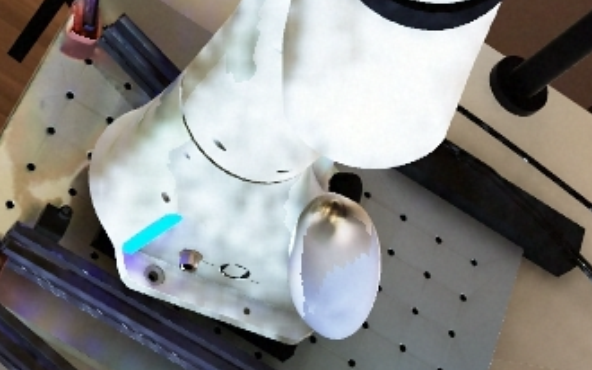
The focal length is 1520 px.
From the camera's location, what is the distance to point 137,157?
110.3 cm

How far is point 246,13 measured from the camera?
3.214 feet

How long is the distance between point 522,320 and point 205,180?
0.43 metres

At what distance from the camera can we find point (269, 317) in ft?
3.83

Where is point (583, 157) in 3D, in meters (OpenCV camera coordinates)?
(0.276, -0.027, 1.488)

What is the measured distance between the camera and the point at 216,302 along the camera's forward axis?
1.15 m

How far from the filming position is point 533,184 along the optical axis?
1.44m

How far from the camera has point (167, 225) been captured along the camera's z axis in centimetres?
108.4

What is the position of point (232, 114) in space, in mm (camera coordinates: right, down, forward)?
(-42, -46, 996)

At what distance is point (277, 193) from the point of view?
3.523ft

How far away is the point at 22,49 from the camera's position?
1.42 m

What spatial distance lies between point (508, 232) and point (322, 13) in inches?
22.89

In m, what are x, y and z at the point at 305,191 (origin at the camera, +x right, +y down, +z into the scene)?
(0.007, 0.004, 1.111)

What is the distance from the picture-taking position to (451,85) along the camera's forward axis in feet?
2.77

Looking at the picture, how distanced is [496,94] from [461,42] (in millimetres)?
624
